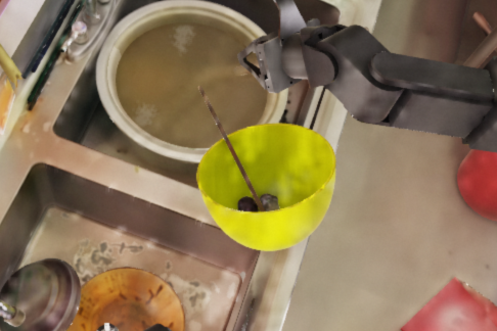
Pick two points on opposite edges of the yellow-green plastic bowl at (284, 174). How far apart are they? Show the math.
Physical size ≈ 21.0 cm
Opposite edges: (206, 207), (336, 164)
Size in pixels = √((336 − 206)² + (207 − 164)²) = 137 px
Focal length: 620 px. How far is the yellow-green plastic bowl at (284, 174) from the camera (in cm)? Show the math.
Depth = focal length × physical size / size in pixels = 620 × 21.0 / 137 = 95.0 cm
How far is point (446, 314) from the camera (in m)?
1.890
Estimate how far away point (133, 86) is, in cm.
119.1
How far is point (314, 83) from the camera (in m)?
0.752
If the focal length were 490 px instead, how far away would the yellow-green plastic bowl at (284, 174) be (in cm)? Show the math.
Depth = focal length × physical size / size in pixels = 490 × 21.0 / 137 = 75.1 cm
